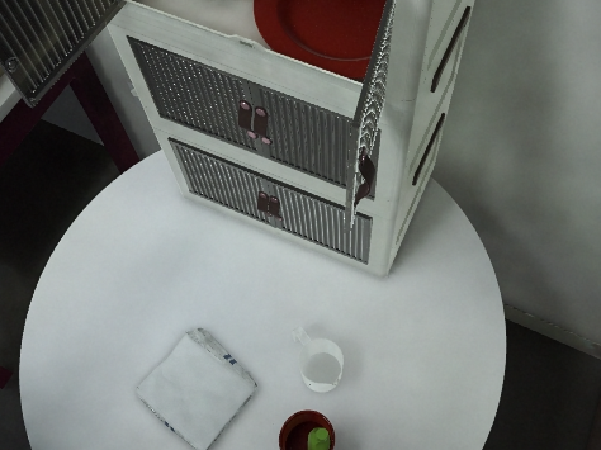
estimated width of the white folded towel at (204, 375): 16.7 centimetres.
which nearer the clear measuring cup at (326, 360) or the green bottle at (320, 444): The green bottle.
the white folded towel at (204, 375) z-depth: 119.4 centimetres.
